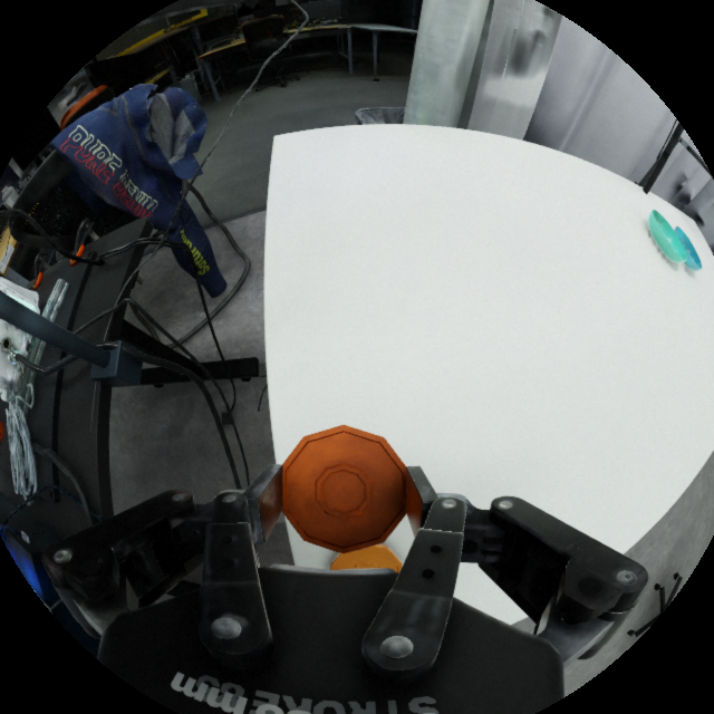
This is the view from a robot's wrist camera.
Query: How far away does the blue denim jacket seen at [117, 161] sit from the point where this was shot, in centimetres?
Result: Roughly 34.0 centimetres.
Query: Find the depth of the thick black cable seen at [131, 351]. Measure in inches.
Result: Roughly 10.9 inches.
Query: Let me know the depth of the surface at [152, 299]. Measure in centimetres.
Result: Roughly 115.6 centimetres.
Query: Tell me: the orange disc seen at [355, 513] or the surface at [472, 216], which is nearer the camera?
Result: The orange disc seen at [355, 513].
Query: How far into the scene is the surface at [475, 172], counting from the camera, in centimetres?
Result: Roughly 33.3 centimetres.
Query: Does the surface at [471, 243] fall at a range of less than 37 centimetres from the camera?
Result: Yes.
